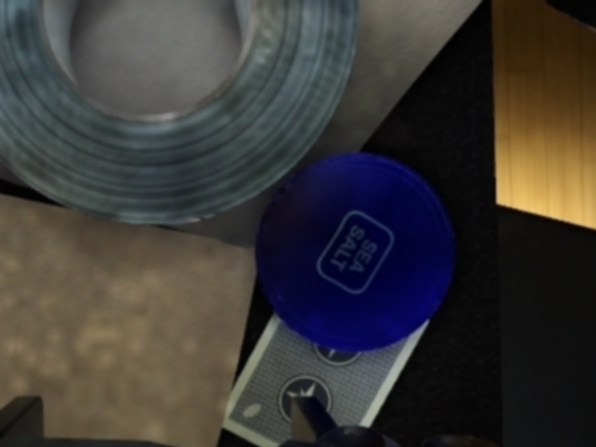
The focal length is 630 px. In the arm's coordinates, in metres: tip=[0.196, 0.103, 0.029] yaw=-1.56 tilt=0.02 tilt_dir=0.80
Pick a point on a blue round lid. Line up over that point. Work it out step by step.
Blue round lid: pixel (386, 231)
Spot straight below the gripper: (184, 356)
Offset right in the image ≈ 0.089 m
Offset up in the image ≈ 0.056 m
Image right, in the arm's axes = (cos(yaw), sin(yaw)) = (cos(-1.56), sin(-1.56)) = (0.011, -1.000)
Image up, in the arm's axes = (-sin(yaw), cos(yaw)) = (1.000, 0.011)
Move = offset right × image right + offset up × image up = 0.089 × (0.011, -1.000) + 0.056 × (1.000, 0.011) = (0.057, -0.088) m
New position = tip + move = (0.196, 0.103) + (0.057, -0.088) = (0.253, 0.015) m
Distance to move = √(0.057² + (-0.088)²) = 0.105 m
Lined up already (within 0.02 m)? 0.105 ≥ 0.02, so no
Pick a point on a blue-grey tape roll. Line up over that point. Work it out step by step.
Blue-grey tape roll: pixel (45, 105)
Spot straight below the gripper: (184, 356)
Offset right in the image ≈ -0.048 m
Offset up in the image ≈ 0.102 m
Image right, in the arm's axes = (cos(yaw), sin(yaw)) = (cos(-1.56), sin(-1.56)) = (0.011, -1.000)
Image up, in the arm's axes = (-sin(yaw), cos(yaw)) = (1.000, 0.011)
Move = offset right × image right + offset up × image up = -0.048 × (0.011, -1.000) + 0.102 × (1.000, 0.011) = (0.101, 0.049) m
New position = tip + move = (0.196, 0.103) + (0.101, 0.049) = (0.297, 0.152) m
Distance to move = √(0.101² + 0.049²) = 0.112 m
Lined up already (within 0.02 m)? 0.112 ≥ 0.02, so no
